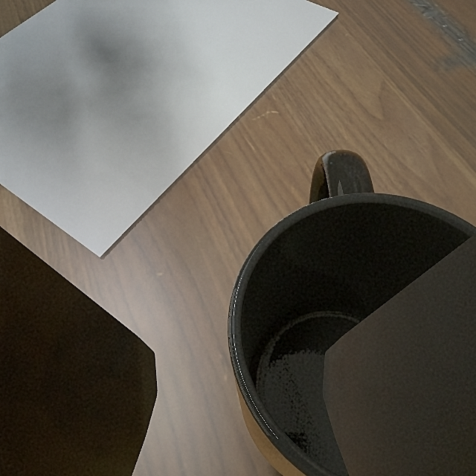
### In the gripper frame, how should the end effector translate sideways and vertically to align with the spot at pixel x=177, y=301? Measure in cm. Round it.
Move 3 centimetres left and 5 centimetres down.

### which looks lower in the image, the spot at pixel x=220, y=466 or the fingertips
In the image, the spot at pixel x=220, y=466 appears lower than the fingertips.

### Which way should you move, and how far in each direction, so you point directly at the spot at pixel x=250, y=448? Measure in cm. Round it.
That's 1 centimetre right and 9 centimetres down.

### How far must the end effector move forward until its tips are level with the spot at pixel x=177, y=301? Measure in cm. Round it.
13 centimetres or so.

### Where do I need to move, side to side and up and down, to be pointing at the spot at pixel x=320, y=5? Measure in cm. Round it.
Translate 7 centimetres right and 14 centimetres up.

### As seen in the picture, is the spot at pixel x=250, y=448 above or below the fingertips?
In the picture, the spot at pixel x=250, y=448 is below the fingertips.

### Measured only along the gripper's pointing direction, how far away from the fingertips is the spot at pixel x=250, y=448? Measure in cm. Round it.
I'd say 8 centimetres.

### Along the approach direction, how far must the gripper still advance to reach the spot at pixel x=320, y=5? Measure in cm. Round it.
32 centimetres forward.

